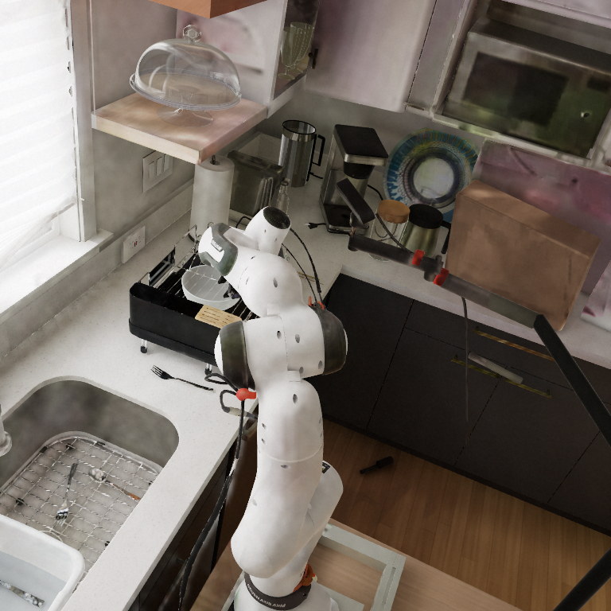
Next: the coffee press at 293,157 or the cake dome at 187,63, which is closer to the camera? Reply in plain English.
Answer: I'd say the cake dome.
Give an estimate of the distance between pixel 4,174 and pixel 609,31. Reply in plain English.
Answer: Best guess: 1.95 meters.
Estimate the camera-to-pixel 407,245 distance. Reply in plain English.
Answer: Estimated at 2.27 meters.
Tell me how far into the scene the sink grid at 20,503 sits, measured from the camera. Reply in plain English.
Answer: I'd say 1.48 meters.
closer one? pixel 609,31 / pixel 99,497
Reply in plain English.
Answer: Pixel 99,497.
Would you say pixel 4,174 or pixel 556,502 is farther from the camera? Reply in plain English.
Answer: The more distant is pixel 556,502.
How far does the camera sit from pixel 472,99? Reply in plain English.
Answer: Approximately 2.03 meters.
